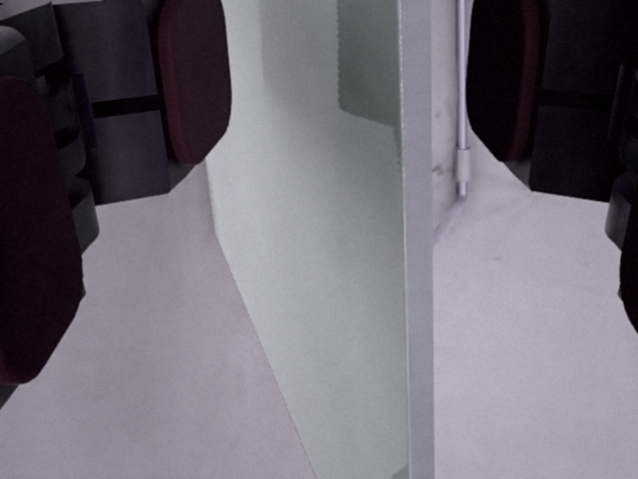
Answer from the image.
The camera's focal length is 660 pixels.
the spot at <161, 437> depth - 456 mm.
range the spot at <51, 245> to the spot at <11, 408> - 446 mm.
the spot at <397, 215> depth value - 92 mm.
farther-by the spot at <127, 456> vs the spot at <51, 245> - 392 mm.
